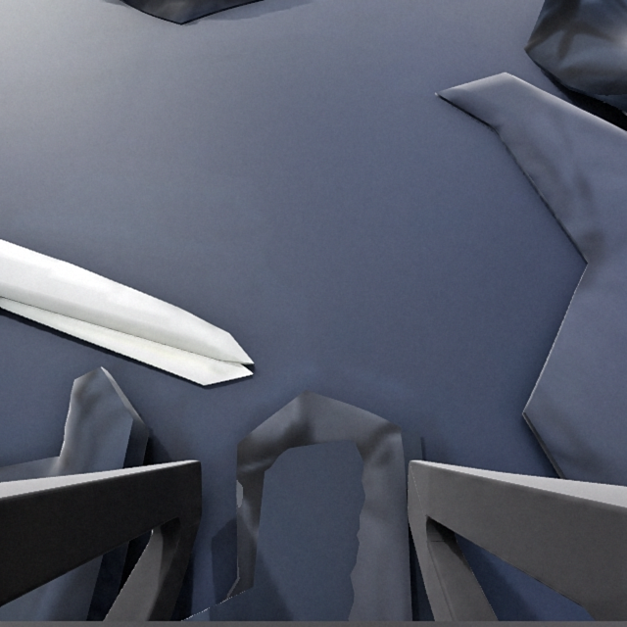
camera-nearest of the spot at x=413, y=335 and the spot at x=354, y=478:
The spot at x=354, y=478.
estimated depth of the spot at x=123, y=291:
12.1 cm.
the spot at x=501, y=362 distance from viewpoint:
11.5 cm.
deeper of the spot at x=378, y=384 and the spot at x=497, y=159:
The spot at x=497, y=159.
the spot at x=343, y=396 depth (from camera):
11.1 cm.
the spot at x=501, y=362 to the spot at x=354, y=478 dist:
5.6 cm.
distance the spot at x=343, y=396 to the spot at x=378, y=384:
1.1 cm.
